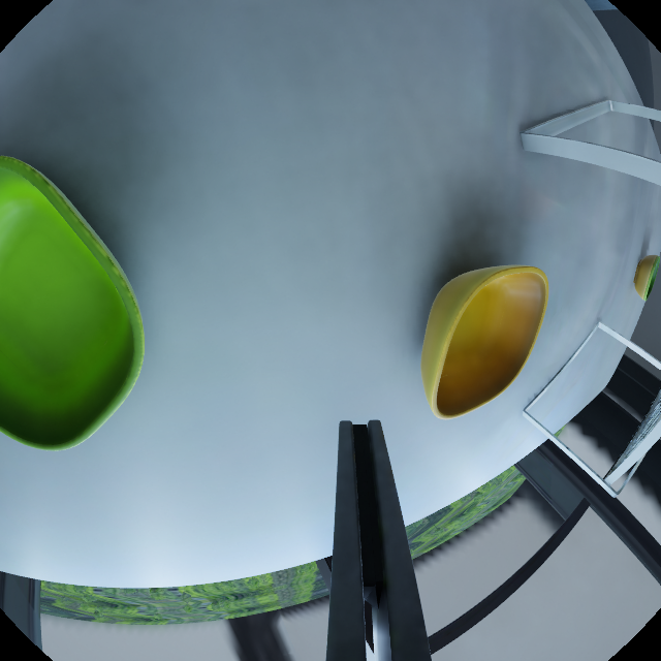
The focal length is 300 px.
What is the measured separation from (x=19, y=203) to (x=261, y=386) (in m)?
0.135

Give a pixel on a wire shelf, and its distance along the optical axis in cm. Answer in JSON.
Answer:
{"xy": [605, 155], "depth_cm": 8.4}

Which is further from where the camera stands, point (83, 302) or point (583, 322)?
point (583, 322)

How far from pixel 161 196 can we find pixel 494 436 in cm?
39.4

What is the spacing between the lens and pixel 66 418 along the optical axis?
82 mm

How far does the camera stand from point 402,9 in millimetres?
74

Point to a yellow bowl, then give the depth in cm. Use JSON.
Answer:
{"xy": [498, 342], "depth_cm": 18.5}

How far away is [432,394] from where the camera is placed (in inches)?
5.51

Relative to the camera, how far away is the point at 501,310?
175 mm

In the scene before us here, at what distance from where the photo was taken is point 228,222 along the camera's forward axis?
0.102 metres

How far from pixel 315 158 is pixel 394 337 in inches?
3.98

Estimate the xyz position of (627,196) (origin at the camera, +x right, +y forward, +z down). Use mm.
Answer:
(405, 229, -183)

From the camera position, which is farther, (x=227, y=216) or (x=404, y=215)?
(x=404, y=215)

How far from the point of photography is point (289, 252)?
11.7cm

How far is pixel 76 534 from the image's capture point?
0.142m

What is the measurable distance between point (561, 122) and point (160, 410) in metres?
0.314

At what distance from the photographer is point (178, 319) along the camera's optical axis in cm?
11.1

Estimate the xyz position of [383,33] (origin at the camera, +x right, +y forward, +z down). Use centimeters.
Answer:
(2.3, 8.0, -12.7)
